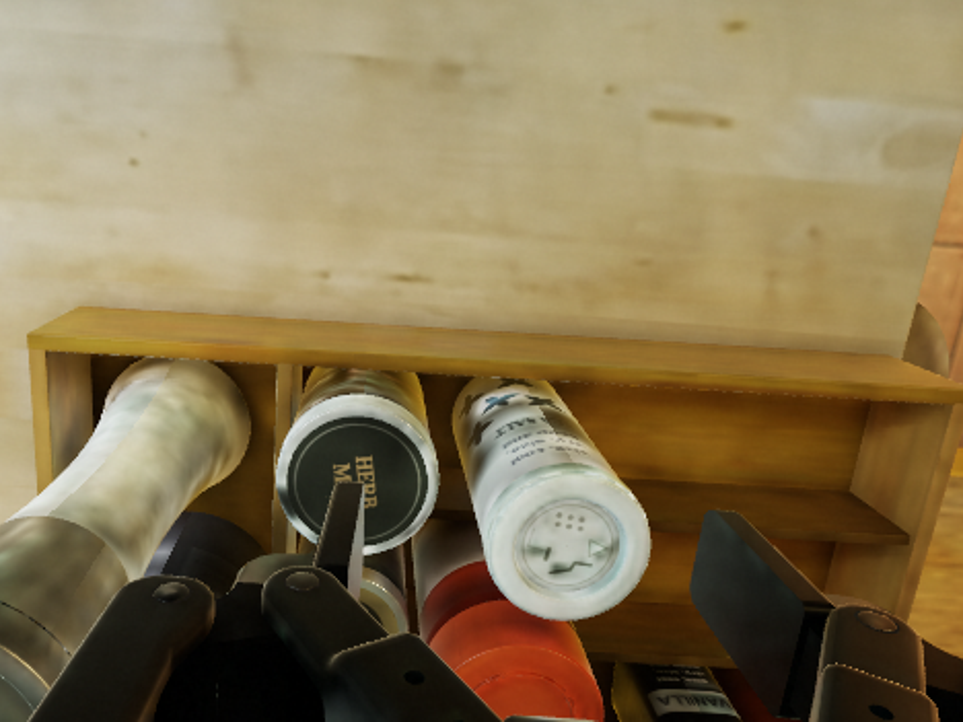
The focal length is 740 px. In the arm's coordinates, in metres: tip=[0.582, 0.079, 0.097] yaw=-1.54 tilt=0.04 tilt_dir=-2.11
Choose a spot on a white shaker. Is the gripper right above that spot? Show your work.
White shaker: pixel (527, 437)
Spot straight below the gripper: (465, 369)
Error right in the image ~ 0.019 m
Error up in the image ~ -0.012 m
Image right, in the arm's axes = (cos(yaw), sin(yaw)) = (cos(-1.54), sin(-1.54)) = (0.031, -1.000)
Image up, in the arm's axes = (-sin(yaw), cos(yaw)) = (1.000, 0.031)
Move = error right * image right + error up * image up = 0.019 * (0.031, -1.000) + (-0.012) * (1.000, 0.031) = (-0.011, -0.019) m
Goal = tip + move = (0.582, 0.079) + (-0.011, -0.019) = (0.571, 0.060) m
Length of the move = sqrt((-0.011)**2 + (-0.019)**2) = 0.022 m
Lined up (within 0.02 m)? 0.022 >= 0.02, so no
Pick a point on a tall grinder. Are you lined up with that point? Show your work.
Tall grinder: pixel (175, 455)
Spot straight below the gripper: (465, 369)
Error right in the image ~ -0.103 m
Error up in the image ~ -0.033 m
Image right, in the arm's axes = (cos(yaw), sin(yaw)) = (cos(-1.54), sin(-1.54)) = (0.031, -1.000)
Image up, in the arm's axes = (-sin(yaw), cos(yaw)) = (1.000, 0.031)
Move = error right * image right + error up * image up = -0.103 * (0.031, -1.000) + (-0.033) * (1.000, 0.031) = (-0.036, 0.102) m
Goal = tip + move = (0.582, 0.079) + (-0.036, 0.102) = (0.546, 0.181) m
Length of the move = sqrt((-0.036)**2 + 0.102**2) = 0.108 m
Lined up (within 0.02 m)? 0.108 >= 0.02, so no
